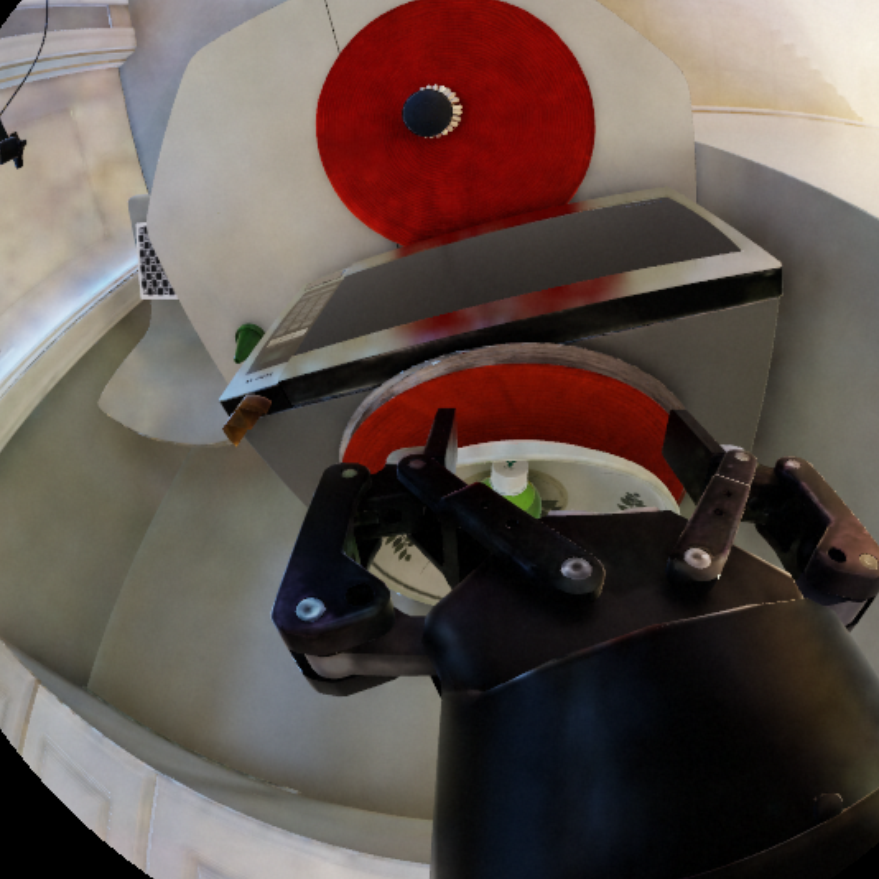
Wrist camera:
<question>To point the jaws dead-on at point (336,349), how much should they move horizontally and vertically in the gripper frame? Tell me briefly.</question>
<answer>The gripper should go 170 millimeters left and 26 millimeters down.</answer>
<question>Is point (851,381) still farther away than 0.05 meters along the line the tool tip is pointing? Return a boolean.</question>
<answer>True</answer>
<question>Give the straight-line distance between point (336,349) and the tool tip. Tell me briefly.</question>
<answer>The distance from the fingertips to point (336,349) is 257 millimeters.</answer>
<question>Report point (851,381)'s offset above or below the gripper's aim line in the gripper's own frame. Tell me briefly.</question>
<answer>Move the gripper 22 millimeters down.</answer>
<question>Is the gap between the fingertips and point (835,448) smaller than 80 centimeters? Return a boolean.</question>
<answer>True</answer>
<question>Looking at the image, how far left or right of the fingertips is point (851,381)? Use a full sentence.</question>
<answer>The off-center distance of point (851,381) from the gripper centerline is 289 millimeters right.</answer>
